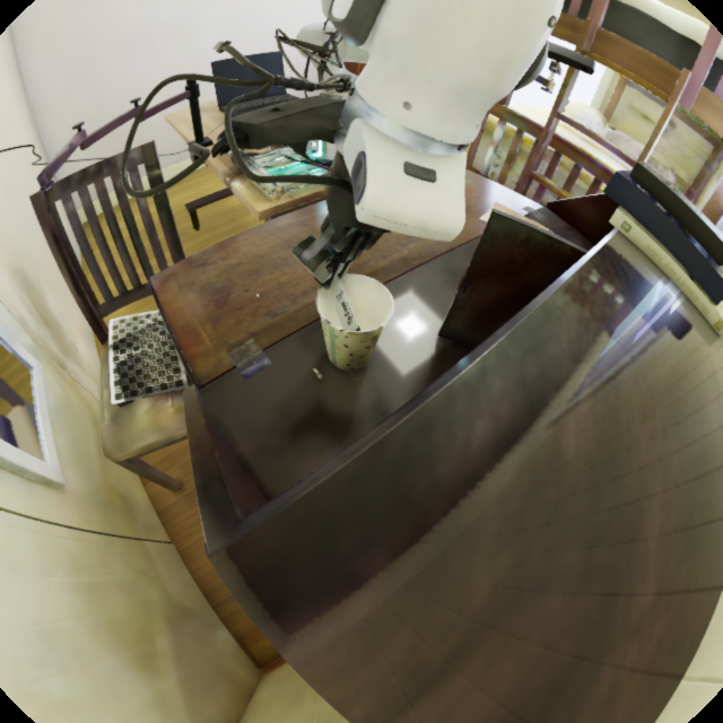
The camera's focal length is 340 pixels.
How far is the white marker at (x=353, y=324) from me, looking through this camera?
~410 millimeters
Tell me how far into the scene the thick dark blue book at (x=713, y=272) sits, measured from the camera.
~212 millimeters
Distance of pixel (x=147, y=637) from the lens?
~438 millimeters
